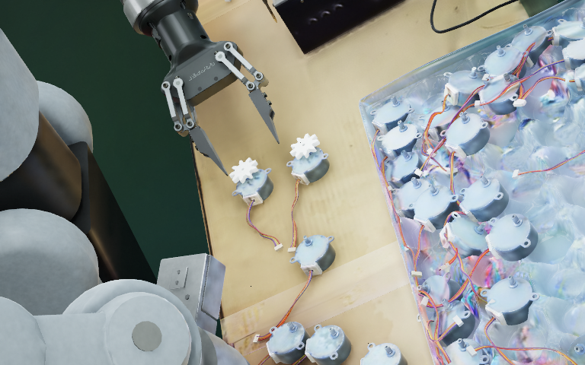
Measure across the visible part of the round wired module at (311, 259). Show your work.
True size ~ 4.1 cm
Endpoints: (304, 272), (325, 237)
Size in pixels = sqrt((325 - 304)**2 + (272 - 237)**2) = 41 px
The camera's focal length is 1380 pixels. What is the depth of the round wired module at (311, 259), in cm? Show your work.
Distance = focal length * true size / size in pixels = 1380 * 4.1 / 41 = 138.0 cm
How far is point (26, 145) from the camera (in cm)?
127.3
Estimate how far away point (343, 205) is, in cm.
140.8
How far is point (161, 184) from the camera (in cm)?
292.2
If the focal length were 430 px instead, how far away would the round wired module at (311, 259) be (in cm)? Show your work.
Distance = focal length * true size / size in pixels = 430 * 4.1 / 41 = 43.0 cm
